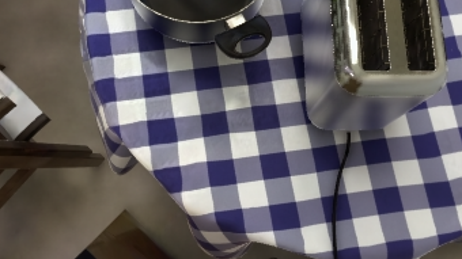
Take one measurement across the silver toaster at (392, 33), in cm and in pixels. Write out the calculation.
Actual span ≈ 20.3 cm
Endpoints: (303, 39), (442, 30)
Span in the image = √((442 - 303)² + (39 - 30)²) = 139 px
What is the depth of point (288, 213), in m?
0.603
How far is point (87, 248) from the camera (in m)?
0.705
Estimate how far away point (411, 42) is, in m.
0.529
